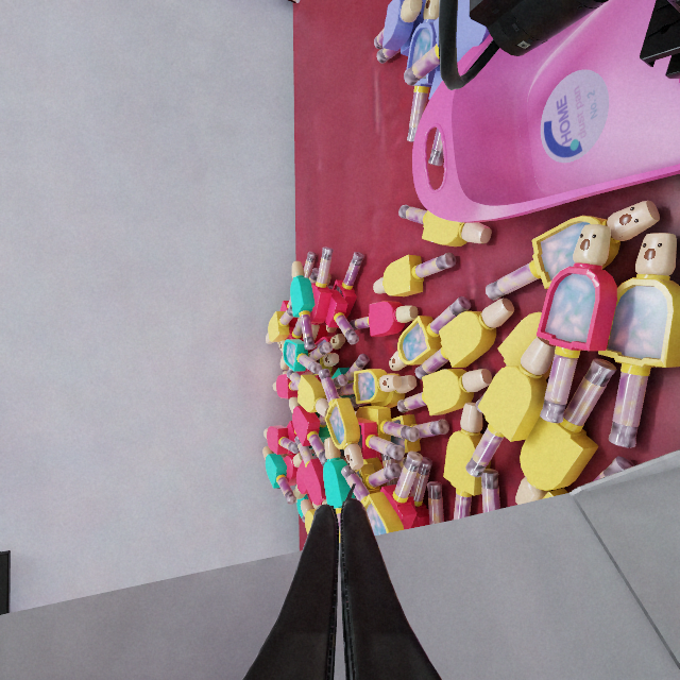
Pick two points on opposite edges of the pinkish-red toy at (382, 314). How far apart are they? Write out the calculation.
Actual size ~ 5.8 cm
Edge pixels: (380, 301), (387, 334)
Size in the image = sqrt((387 - 380)**2 + (334 - 301)**2) = 34 px
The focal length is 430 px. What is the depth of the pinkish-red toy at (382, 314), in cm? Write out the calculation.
Depth = focal length * actual size / size in the image = 430 * 5.8 / 34 = 73.4 cm
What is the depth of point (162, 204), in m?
0.99
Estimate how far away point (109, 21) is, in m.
0.96
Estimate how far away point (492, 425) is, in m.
0.48
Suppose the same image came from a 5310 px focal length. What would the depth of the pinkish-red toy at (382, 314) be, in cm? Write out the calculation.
Depth = focal length * actual size / size in the image = 5310 * 5.8 / 34 = 905.8 cm
